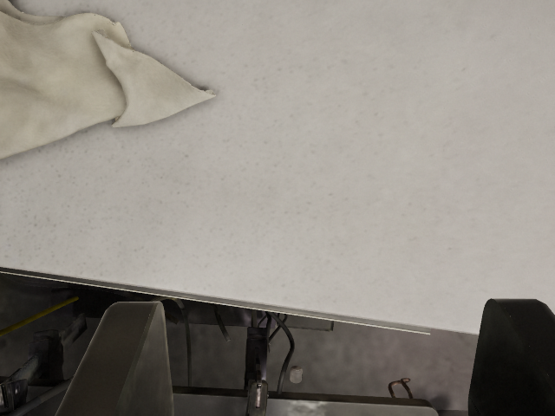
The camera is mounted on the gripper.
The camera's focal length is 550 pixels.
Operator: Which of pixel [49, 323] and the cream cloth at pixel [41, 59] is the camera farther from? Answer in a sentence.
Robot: Pixel [49, 323] is farther.
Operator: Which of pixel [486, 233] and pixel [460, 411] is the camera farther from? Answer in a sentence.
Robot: Pixel [460, 411] is farther.
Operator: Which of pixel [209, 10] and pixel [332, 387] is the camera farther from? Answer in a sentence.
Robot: Pixel [332, 387] is farther.
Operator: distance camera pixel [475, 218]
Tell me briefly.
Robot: 0.462 meters or so.
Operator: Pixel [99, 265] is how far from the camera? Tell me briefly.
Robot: Close to 0.447 meters.
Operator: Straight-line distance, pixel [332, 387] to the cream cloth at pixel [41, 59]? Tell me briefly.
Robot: Close to 1.134 meters.
